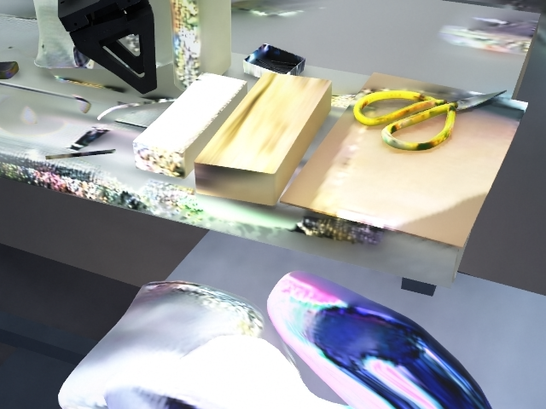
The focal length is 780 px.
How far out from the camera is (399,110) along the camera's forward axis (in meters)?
0.77

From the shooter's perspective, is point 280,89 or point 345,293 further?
point 280,89

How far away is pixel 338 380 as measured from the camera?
636 millimetres

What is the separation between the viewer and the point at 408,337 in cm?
65.8

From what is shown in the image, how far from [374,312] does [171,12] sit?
0.36 metres

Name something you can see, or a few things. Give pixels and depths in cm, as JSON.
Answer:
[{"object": "thin dark rod", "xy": [104, 152], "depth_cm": 73.4}, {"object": "yellow handled scissors", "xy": [386, 134], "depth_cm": 73.4}, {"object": "light yellow block", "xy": [287, 123], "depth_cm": 71.5}]

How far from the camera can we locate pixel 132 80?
67.2 centimetres

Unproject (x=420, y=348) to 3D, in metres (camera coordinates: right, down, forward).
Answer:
(0.123, 0.120, 0.652)

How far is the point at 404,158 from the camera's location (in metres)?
0.72

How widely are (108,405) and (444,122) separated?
0.41m

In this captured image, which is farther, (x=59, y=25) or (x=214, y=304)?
(x=59, y=25)

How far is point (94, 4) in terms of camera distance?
1.973 ft

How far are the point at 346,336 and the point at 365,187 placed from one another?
12.9cm

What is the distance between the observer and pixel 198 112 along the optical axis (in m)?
0.74

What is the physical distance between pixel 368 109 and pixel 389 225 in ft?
0.65

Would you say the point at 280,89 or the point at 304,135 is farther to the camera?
the point at 280,89

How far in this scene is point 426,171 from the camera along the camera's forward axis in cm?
70.0

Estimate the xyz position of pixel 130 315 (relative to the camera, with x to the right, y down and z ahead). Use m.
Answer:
(-0.136, 0.106, 0.746)
